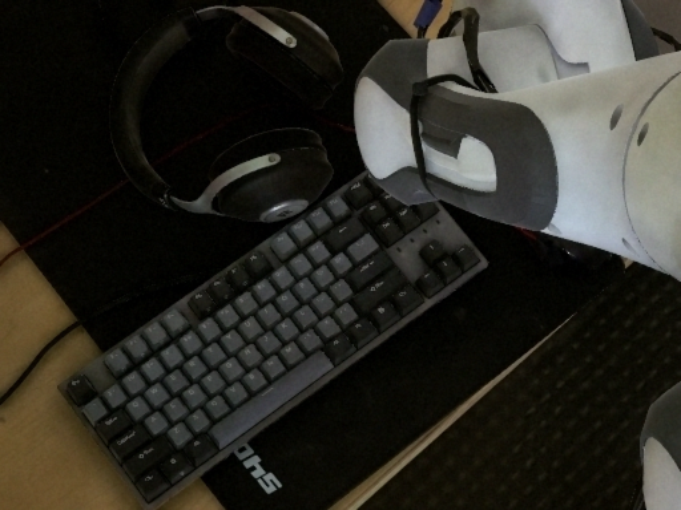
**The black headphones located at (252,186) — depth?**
122 cm.

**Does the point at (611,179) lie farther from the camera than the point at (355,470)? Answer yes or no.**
No.

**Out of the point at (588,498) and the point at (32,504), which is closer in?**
The point at (32,504).

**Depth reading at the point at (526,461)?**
200 cm.

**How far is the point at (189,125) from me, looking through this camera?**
134 cm.

